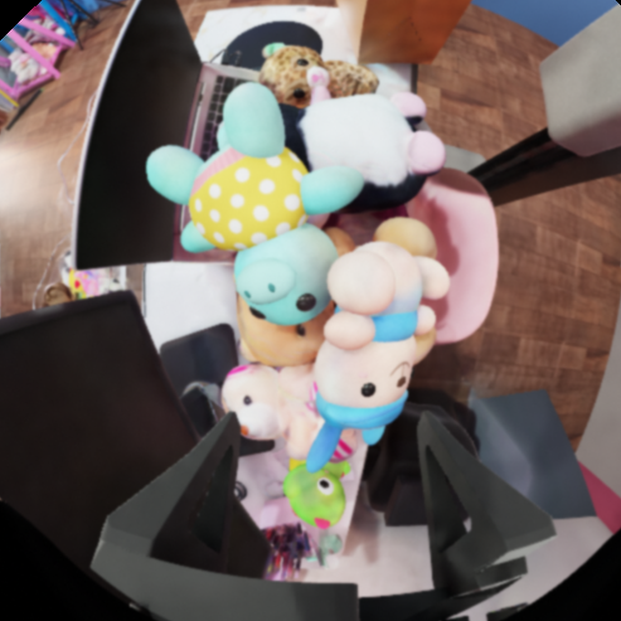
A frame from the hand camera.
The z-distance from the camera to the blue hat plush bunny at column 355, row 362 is 22.6 cm.
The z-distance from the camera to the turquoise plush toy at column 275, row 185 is 20.5 cm.
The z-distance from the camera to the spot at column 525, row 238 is 119.8 cm.
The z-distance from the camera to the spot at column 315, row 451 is 27.7 cm.
